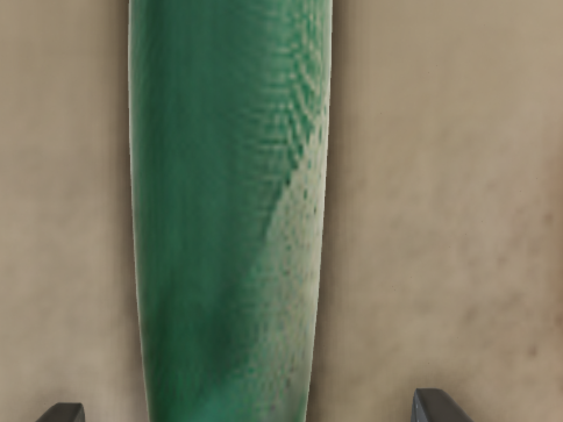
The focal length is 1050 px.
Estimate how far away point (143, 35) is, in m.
0.108
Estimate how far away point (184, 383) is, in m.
0.106
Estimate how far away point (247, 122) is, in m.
0.104
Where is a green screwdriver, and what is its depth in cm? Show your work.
Location: (200, 37)
Edge pixels: (130, 144), (327, 144)
Apparent size = 327 - 130 = 197 px
Real size ≈ 2.1 cm
Depth = focal length * real size / apparent size = 1050 * 2.1 / 197 = 11.2 cm
